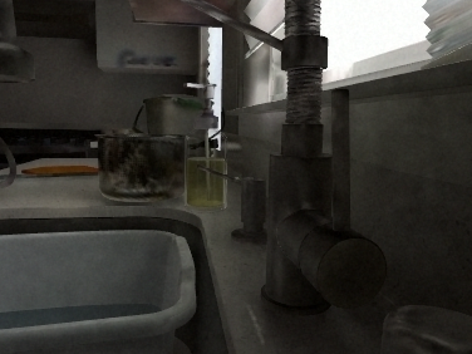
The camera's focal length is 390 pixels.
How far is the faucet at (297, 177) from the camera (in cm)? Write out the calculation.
True size ~ 18.0 cm
Opposite edges: (295, 314), (299, 66)
Apparent size = sqrt((299 - 295)**2 + (314 - 66)**2) = 248 px
Distance = focal length * true size / apparent size = 390 * 18.0 / 248 = 28.3 cm
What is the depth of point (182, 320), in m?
0.36
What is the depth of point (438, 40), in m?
0.31
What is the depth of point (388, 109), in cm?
31.4
